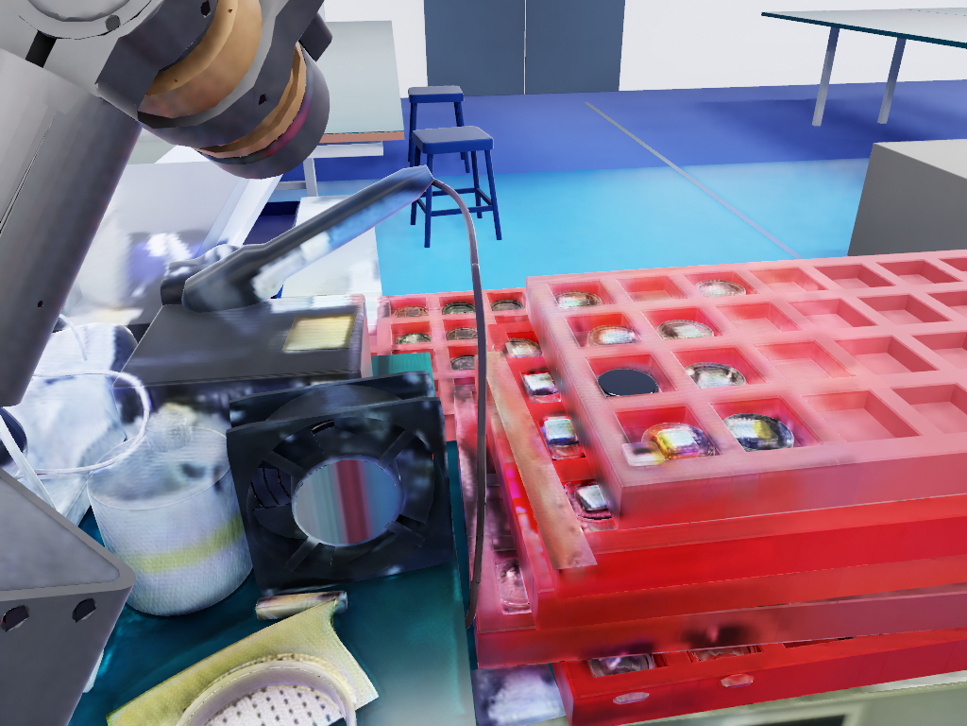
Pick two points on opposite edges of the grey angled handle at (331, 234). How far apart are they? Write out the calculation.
Actual size ≈ 20.0 cm
Opposite edges: (184, 308), (430, 185)
Apparent size = √((430 − 184)² + (308 − 185)²) = 275 px
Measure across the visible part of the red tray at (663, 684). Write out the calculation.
Actual size ≈ 4.1 cm
Opposite edges: (759, 644), (764, 702)
Apparent size = √((764 − 759)² + (702 − 644)²) = 58 px
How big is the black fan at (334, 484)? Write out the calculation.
Actual size ≈ 12.0 cm
Opposite edges: (238, 499), (448, 467)
Apparent size = √((448 − 238)² + (499 − 467)²) = 212 px
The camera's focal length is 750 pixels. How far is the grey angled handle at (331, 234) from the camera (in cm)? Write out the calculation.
Depth = focal length × actual size / apparent size = 750 × 20.0 / 275 = 54.5 cm
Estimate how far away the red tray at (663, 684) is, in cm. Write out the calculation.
Depth = focal length × actual size / apparent size = 750 × 4.1 / 58 = 53.0 cm
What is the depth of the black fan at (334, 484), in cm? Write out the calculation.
Depth = focal length × actual size / apparent size = 750 × 12.0 / 212 = 42.5 cm
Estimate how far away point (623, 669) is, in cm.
51.6
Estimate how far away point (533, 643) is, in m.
0.506
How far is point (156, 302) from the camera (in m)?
0.602
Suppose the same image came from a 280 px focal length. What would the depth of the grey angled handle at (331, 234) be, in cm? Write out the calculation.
Depth = focal length × actual size / apparent size = 280 × 20.0 / 275 = 20.4 cm
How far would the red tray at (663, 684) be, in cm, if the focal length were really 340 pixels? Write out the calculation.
Depth = focal length × actual size / apparent size = 340 × 4.1 / 58 = 24.0 cm
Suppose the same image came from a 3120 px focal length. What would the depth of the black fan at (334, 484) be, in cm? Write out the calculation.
Depth = focal length × actual size / apparent size = 3120 × 12.0 / 212 = 176.6 cm
